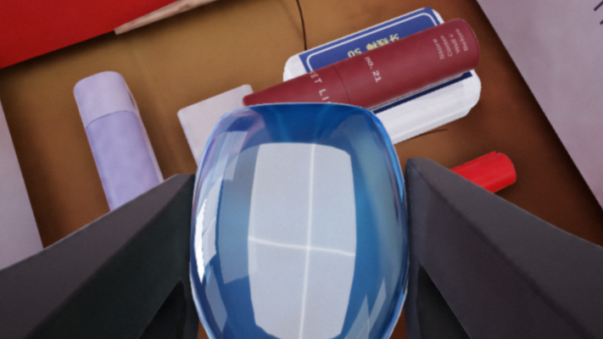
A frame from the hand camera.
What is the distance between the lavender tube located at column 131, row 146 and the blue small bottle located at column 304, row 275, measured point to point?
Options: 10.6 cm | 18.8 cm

18.8 cm

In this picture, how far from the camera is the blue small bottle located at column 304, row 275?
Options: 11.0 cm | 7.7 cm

7.7 cm

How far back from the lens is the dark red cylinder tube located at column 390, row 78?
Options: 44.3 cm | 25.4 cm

25.4 cm

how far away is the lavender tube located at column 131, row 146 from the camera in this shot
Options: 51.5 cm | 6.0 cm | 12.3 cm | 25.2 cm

25.2 cm

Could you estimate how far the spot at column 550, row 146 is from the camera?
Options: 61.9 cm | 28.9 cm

28.9 cm

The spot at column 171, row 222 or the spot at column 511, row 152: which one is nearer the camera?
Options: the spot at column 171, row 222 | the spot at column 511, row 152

the spot at column 171, row 222

